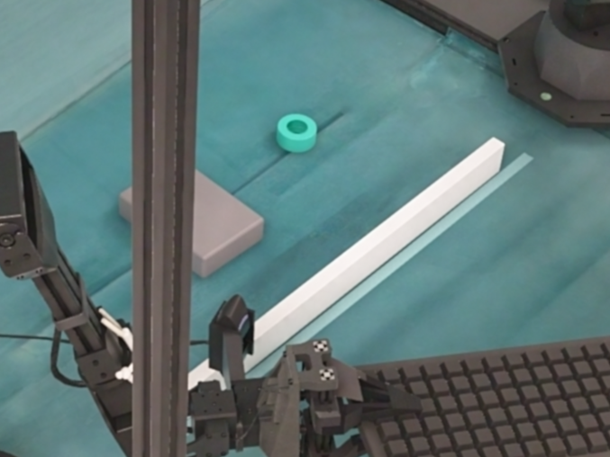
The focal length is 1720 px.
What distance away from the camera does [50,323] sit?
1700 millimetres

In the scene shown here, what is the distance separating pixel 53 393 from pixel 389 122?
539 millimetres

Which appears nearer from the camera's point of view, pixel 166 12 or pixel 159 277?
pixel 166 12

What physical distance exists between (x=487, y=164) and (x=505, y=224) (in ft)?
0.234

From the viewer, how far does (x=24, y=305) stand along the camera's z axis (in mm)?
1714

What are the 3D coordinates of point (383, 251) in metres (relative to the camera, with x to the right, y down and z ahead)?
(0.081, 0.024, 1.775)

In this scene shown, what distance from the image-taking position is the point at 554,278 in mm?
1796

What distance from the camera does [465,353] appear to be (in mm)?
1486

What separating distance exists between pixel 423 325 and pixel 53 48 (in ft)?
1.694

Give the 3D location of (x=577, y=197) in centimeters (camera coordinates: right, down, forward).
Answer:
(29.8, -3.4, 188.8)

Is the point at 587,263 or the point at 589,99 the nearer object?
the point at 587,263

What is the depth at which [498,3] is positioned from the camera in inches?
84.06

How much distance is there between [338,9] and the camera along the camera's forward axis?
2.098 meters

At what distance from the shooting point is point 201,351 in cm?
168.7

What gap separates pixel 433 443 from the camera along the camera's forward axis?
139.9 centimetres

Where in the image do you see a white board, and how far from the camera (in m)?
(440, 202), 1.825 m

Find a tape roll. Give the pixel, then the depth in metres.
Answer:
[293,124], 1.931 metres

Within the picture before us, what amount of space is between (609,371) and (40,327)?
0.563 metres

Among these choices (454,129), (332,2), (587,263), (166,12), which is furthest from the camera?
(332,2)
